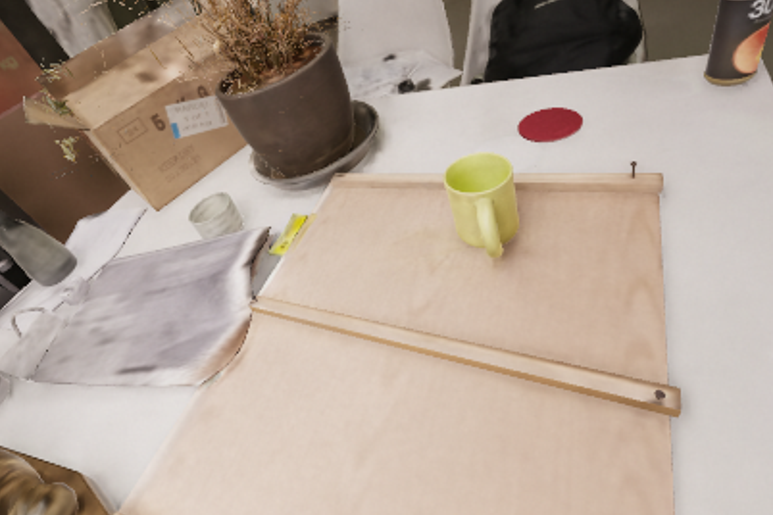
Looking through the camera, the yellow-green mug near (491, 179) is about 21.1 inches away.
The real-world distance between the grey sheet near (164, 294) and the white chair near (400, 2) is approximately 53.7 inches.
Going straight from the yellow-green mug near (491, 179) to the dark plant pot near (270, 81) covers 15.8 inches.
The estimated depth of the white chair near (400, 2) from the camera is 61.0 inches.
